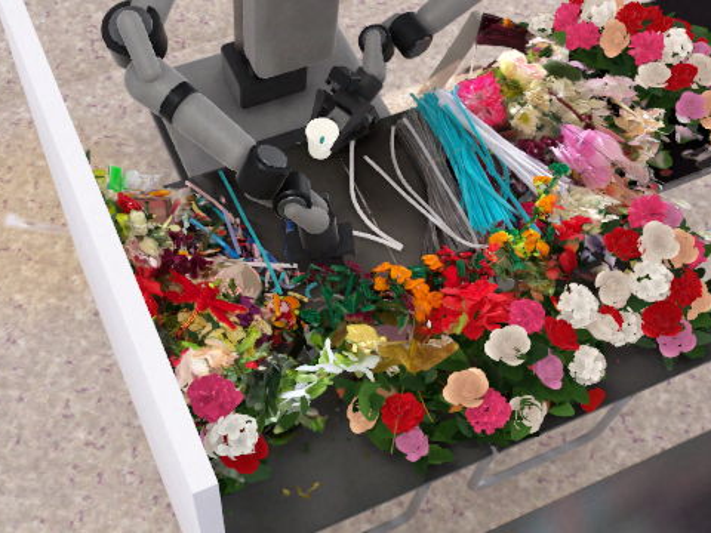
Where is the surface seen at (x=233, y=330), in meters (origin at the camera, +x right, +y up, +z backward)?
(-0.173, -0.091, -1.382)

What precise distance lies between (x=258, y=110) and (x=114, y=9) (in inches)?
29.59

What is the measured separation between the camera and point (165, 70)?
4.547ft

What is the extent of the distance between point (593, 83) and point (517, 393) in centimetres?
58.9

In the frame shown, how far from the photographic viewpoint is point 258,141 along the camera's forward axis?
6.860 feet

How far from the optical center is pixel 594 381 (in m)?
1.442

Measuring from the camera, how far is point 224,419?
1153 millimetres

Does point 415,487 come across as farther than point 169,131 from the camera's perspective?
No

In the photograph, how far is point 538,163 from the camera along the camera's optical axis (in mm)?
1581

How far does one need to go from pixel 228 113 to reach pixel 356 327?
94.0cm

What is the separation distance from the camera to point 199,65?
86.27 inches

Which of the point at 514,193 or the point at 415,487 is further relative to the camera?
the point at 514,193

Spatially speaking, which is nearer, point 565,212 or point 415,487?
point 415,487

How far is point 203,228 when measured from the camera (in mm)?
1608

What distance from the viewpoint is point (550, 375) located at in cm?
136.0

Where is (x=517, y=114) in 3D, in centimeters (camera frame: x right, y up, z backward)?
(26.9, 25.3, -164.3)

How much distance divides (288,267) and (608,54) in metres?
0.686

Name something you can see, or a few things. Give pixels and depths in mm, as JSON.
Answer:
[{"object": "artificial flowers", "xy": [476, 370], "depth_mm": 1347}]
